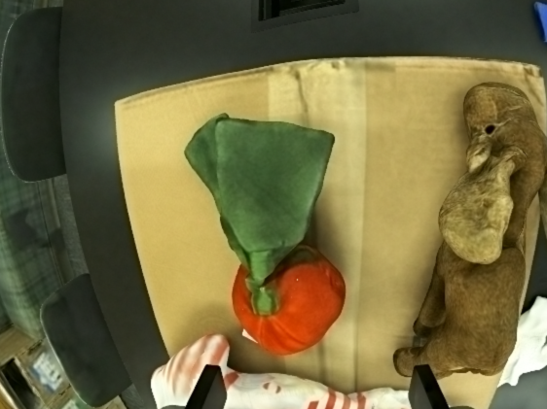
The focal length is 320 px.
Q1. Tell me the end-effector-frame translation to the spot at x=368, y=197. Reply in plain English.
A1. Roughly 3 centimeters right, 6 centimeters up and 10 centimeters forward.

Q2. Check whether the brown toy at x=462, y=289 lies right of the TCP. Answer yes or no.
A2. yes

Q3. Side of the plush toy at x=282, y=166 with respect to the end effector: left or right? Reply in plain English.
A3. The plush toy at x=282, y=166? left.

Q4. Before grasping the spot at x=141, y=185, what lateral and vertical alignment move is needed? Reply in plain English.
A4. Needs 15 centimeters left and 7 centimeters up to point at the spot at x=141, y=185.

Q5. If I want the fingers aimed exactly at the spot at x=201, y=207, how do I shift them without going forward? Reply in plain English.
A5. That's 9 centimeters left and 5 centimeters up.

Q6. Along the gripper's pointing direction, would the spot at x=201, y=207 lie beyond a 5.9 centimeters advance? Answer yes or no.
A6. yes

